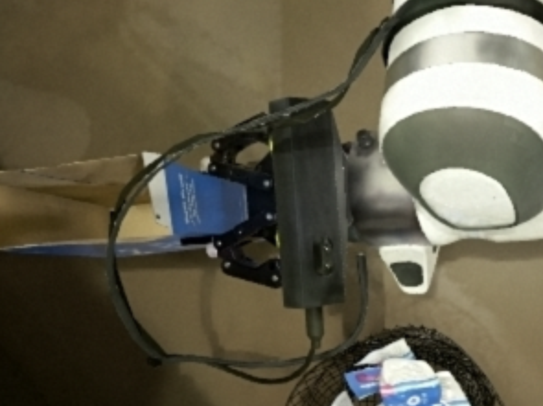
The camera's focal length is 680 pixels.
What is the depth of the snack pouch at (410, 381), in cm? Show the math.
True size ~ 5.3 cm
Endpoints: (381, 391), (436, 373)
Size in pixels = sqrt((436 - 381)**2 + (391 - 373)**2) = 58 px
Distance = focal length * true size / size in pixels = 680 * 5.3 / 58 = 62.1 cm
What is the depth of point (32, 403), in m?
0.778
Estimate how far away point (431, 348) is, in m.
0.661
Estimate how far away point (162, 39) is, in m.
0.752
